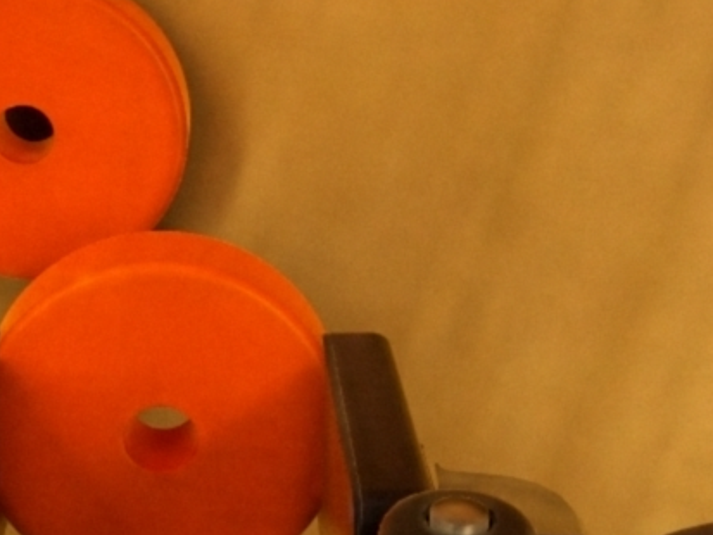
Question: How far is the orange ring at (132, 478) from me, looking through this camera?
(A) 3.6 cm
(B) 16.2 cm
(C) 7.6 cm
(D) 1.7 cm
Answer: B

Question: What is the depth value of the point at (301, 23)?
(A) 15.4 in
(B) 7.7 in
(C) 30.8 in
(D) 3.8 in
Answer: B

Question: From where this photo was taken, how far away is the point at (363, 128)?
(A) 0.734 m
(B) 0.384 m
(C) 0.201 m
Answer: C

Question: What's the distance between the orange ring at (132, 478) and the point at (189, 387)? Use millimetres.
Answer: 12 mm.

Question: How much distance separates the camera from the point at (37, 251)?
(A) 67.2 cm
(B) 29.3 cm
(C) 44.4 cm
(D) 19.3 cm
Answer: D

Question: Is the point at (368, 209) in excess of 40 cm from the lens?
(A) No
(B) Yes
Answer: A

